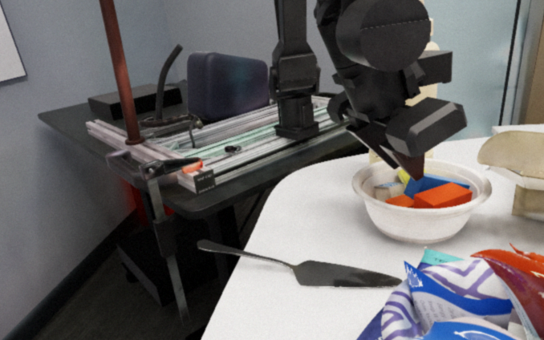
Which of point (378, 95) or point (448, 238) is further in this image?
point (448, 238)

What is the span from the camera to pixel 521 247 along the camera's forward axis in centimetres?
44.2

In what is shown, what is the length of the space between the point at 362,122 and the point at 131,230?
1914mm

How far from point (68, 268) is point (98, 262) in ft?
0.645

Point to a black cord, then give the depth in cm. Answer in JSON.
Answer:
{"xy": [167, 63], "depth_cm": 76.6}

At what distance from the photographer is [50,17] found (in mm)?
1601

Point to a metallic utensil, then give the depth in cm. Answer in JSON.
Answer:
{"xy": [323, 273], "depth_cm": 42.7}

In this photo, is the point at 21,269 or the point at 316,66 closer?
the point at 316,66

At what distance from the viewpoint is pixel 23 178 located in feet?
4.679

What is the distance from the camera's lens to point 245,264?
0.460m

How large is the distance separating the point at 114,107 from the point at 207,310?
0.842 meters

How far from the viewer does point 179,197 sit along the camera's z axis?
2.083ft

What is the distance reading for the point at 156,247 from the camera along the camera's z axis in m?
1.580

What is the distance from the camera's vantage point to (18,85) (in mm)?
1422

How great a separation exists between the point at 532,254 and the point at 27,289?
1.658 metres

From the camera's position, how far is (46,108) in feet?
5.106

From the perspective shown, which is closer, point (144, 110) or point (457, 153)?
point (457, 153)

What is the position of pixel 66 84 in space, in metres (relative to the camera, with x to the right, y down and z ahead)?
(-0.908, -0.376, 1.676)

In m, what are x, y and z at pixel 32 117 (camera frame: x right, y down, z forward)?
(-0.945, -0.206, 1.481)
